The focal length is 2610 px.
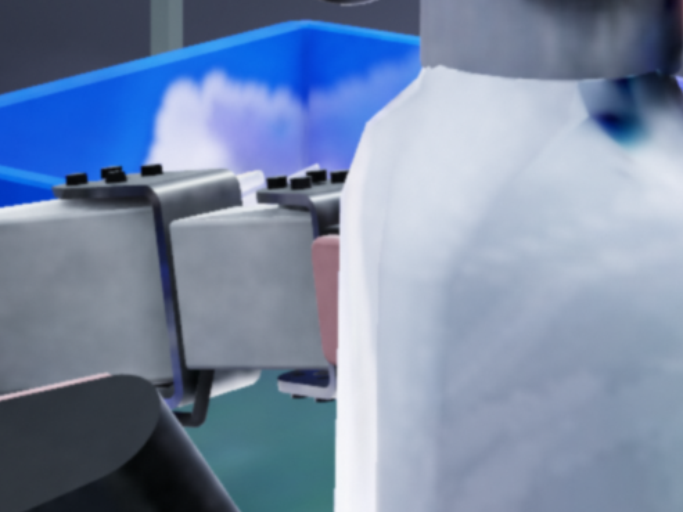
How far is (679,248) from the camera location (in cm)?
32.6

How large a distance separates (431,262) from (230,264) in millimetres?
140

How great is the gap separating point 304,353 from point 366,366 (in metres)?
0.112

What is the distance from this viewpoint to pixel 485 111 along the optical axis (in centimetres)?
32.8

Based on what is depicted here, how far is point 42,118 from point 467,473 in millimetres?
1071

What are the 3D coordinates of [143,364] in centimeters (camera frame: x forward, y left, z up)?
(47.7, 3.6, -2.0)

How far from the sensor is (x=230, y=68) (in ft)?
4.966

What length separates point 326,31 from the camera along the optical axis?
1.561 m

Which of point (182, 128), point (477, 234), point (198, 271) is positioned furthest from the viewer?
point (182, 128)

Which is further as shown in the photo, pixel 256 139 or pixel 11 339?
pixel 256 139

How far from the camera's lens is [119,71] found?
143.3 centimetres

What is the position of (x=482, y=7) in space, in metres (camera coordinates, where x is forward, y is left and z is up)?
(0.328, -0.018, 0.031)

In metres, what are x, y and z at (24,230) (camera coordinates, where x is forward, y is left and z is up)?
(0.478, 0.058, 0.005)

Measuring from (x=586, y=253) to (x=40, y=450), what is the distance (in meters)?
0.094

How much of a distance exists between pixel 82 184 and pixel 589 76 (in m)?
0.175

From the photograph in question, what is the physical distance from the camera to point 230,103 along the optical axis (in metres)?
1.519

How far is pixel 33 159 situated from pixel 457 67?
1.064 metres

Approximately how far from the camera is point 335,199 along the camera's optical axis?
0.443 meters

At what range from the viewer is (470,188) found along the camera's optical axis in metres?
0.322

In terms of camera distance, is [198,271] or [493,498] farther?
[198,271]

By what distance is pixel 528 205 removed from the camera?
1.058 feet

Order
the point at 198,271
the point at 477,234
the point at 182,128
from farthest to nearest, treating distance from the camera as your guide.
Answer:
the point at 182,128 → the point at 198,271 → the point at 477,234
